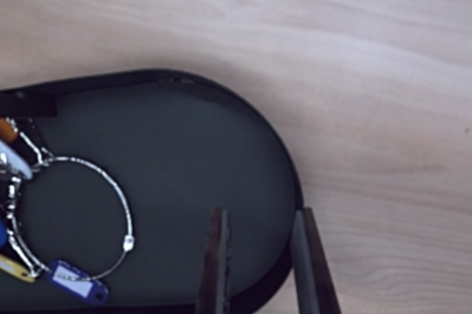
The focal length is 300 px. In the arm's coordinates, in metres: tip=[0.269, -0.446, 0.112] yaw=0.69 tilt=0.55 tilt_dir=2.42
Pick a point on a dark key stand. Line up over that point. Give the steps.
Dark key stand: pixel (220, 150)
Going straight down, the gripper lands at: (265, 193)
Error right in the picture ≈ -0.027 m
Error up in the picture ≈ 0.027 m
Picture right, in the arm's axes = (cos(yaw), sin(yaw)) = (cos(0.69), sin(0.69)) = (0.771, 0.637)
Picture up, in the arm's axes = (-sin(yaw), cos(yaw)) = (-0.637, 0.771)
Move = error right × picture right + error up × picture up = -0.027 × (0.771, 0.637) + 0.027 × (-0.637, 0.771) = (-0.038, 0.004) m
Target = tip + move = (0.269, -0.446) + (-0.038, 0.004) = (0.231, -0.442) m
Length of the move = √((-0.038)² + 0.004²) = 0.038 m
Lined up already (within 0.02 m)? 0.038 ≥ 0.02, so no
